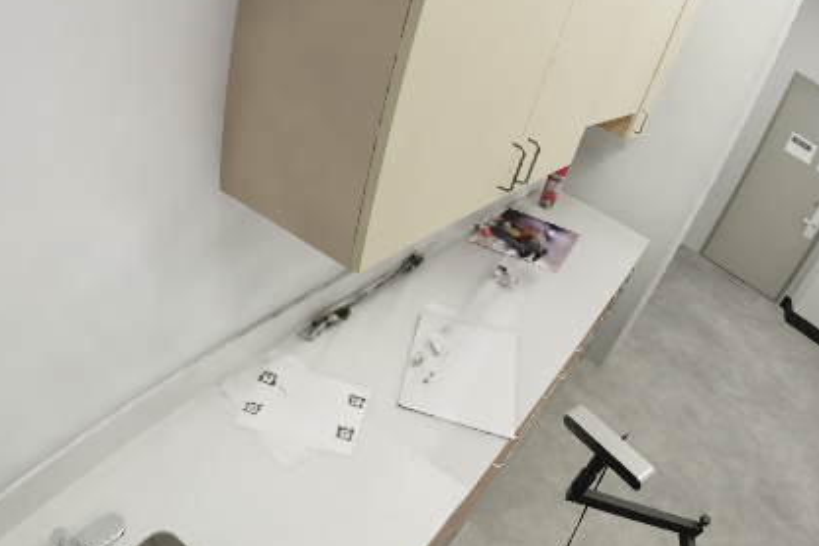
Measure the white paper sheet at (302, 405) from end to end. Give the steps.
Physical size ≈ 27.9 cm
Edge pixels: (249, 391), (361, 422)
Apparent size = √((361 - 249)² + (422 - 391)²) = 116 px
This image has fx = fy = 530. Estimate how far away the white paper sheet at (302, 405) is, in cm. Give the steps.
Depth = focal length · physical size / apparent size = 530 · 27.9 / 116 = 127.5 cm
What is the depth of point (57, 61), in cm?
45.8
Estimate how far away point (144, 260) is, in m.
0.793
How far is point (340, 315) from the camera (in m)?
1.440
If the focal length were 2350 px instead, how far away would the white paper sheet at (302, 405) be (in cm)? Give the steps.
Depth = focal length · physical size / apparent size = 2350 · 27.9 / 116 = 565.2 cm
